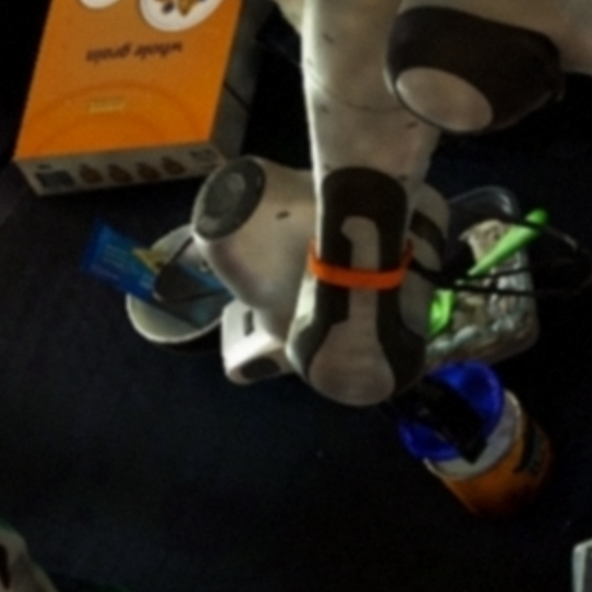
Ranking the point at (370, 262) and the point at (88, 253) by distance from the camera, which comes out farther?
the point at (88, 253)

Give me the depth of the point at (74, 437). Report lengths in metres.
4.7 m

For this image, determine the depth of the point at (427, 2). Report lengths in metres.
3.8 m

If I'm looking through this camera, how far away is the point at (575, 300)? Report lengths in metres.
4.6 m

Can you tell how far the point at (46, 92) is from the camera? Report lengths in metres.
4.9 m

Please report the distance between the lens and the point at (564, 272). Report lengths in metres.
4.6 m

Can you measure the point at (88, 253) to the point at (427, 2)? Report lengths in metres.
1.0 m

